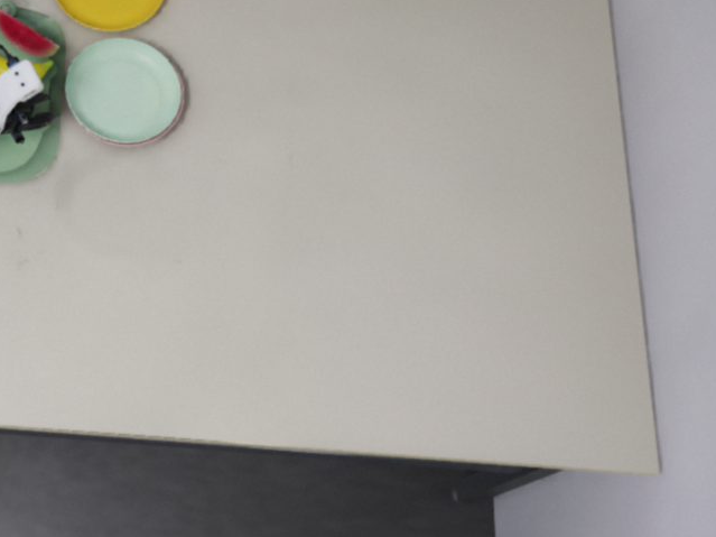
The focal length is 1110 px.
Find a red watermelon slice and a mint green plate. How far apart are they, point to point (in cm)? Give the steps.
Red watermelon slice: pixel (18, 39), depth ≈ 185.4 cm
Mint green plate: pixel (146, 88), depth ≈ 186.8 cm
Gap across the image ≈ 22.6 cm
Depth gap = 186.8 - 185.4 = 1.4 cm
Distance = √(gap across the image² + depth gap²) = √(22.6² + 1.4²) = 22.6 cm
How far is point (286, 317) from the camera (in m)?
1.747
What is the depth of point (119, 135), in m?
1.822
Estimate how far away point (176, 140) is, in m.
1.848
